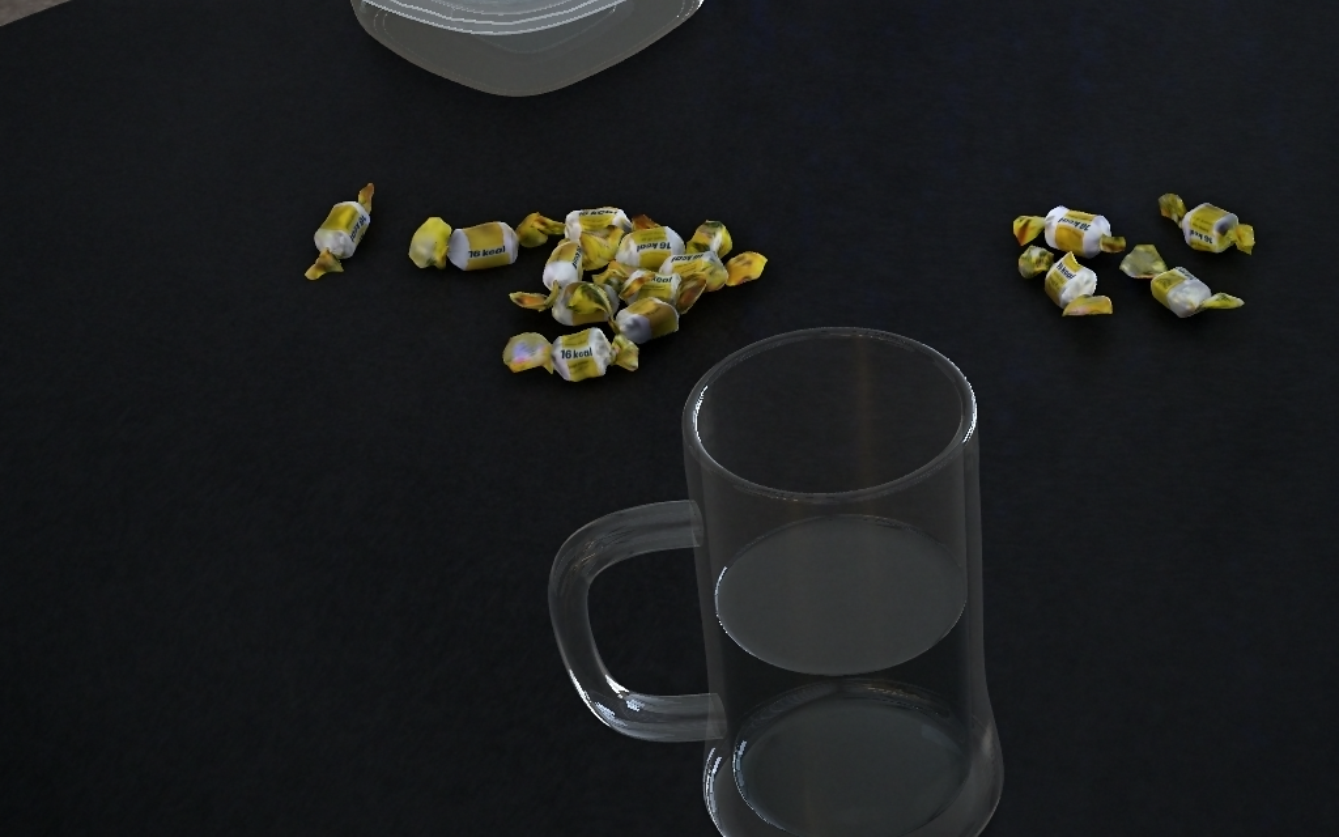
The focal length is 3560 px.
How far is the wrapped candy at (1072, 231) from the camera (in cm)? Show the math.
Actual size ≈ 4.5 cm
Opposite edges: (1014, 220), (1125, 242)
Size in pixels = √((1125 − 1014)² + (242 − 220)²) = 113 px
Distance = focal length × actual size ÷ size in pixels = 3560 × 4.5 ÷ 113 = 141.8 cm
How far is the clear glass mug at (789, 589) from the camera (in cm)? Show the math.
Actual size ≈ 12.9 cm
Opposite edges: (549, 608), (981, 575)
Size in pixels = √((981 − 549)² + (608 − 575)²) = 433 px
Distance = focal length × actual size ÷ size in pixels = 3560 × 12.9 ÷ 433 = 106.1 cm
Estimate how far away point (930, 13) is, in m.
1.53
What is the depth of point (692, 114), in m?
1.48
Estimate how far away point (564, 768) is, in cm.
116.1
